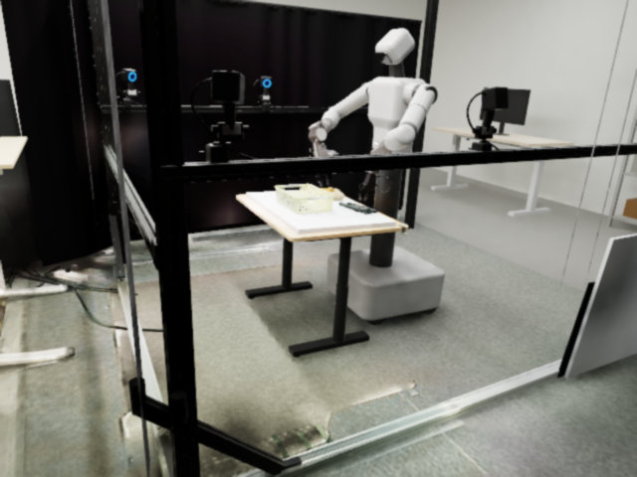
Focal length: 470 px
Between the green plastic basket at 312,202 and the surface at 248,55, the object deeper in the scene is the surface at 248,55.
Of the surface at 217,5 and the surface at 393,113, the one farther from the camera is the surface at 217,5.
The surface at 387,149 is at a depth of seven feet.
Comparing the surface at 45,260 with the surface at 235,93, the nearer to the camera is the surface at 235,93.
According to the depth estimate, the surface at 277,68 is eleven feet from the camera.
